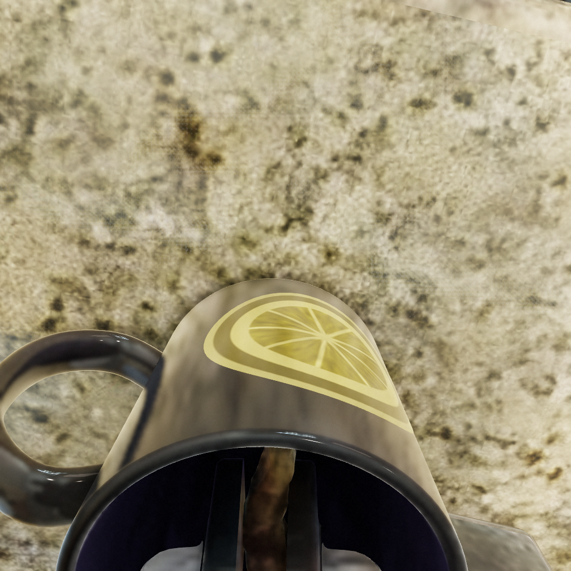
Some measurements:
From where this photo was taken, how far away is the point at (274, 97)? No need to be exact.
It's 17 cm away.
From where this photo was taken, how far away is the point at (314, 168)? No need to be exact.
Somewhere near 17 cm.
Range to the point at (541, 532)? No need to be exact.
About 22 cm from the camera.
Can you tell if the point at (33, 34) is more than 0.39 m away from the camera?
No
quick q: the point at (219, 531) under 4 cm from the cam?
No
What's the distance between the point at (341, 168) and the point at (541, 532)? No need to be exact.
18 cm or so.
